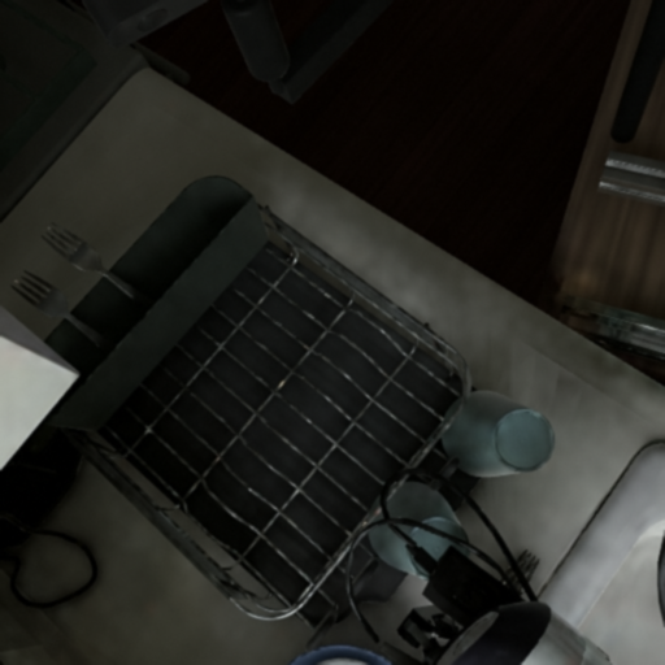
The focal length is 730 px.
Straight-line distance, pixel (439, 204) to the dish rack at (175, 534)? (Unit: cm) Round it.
134
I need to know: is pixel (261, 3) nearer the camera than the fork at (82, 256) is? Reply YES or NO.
YES
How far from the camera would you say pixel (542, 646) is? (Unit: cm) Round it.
42
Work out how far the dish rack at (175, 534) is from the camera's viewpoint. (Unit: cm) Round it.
74
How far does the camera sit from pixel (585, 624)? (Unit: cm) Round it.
87
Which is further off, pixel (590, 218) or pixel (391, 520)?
pixel (590, 218)
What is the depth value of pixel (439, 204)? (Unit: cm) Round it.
189
